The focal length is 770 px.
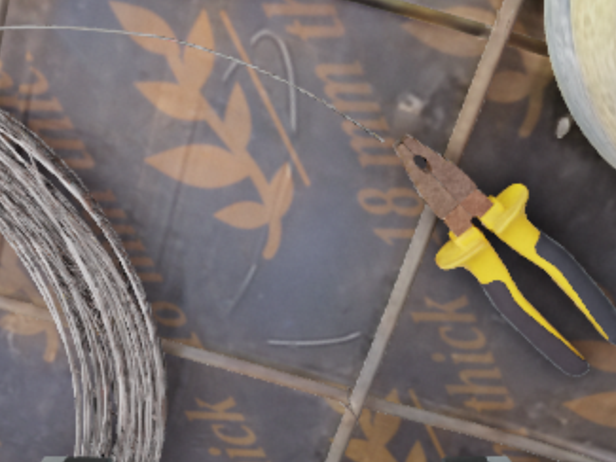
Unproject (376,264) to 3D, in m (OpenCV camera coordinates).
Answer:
(0.045, 0.023, 0.512)

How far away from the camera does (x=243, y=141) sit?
49.6 cm

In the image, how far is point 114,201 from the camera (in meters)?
0.511

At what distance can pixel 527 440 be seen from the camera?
20.63 inches

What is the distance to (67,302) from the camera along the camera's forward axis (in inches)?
18.78

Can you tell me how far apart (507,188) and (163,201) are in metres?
0.218

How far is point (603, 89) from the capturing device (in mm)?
352

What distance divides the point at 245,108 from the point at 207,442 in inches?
9.53

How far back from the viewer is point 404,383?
0.533m

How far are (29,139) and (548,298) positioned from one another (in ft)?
1.140

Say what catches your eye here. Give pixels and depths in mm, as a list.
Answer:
- wire coil (88,256): 487 mm

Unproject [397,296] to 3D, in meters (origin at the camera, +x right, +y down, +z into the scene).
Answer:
(0.056, 0.042, 0.489)

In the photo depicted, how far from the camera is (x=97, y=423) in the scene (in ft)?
1.572

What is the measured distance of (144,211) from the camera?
1.678 feet
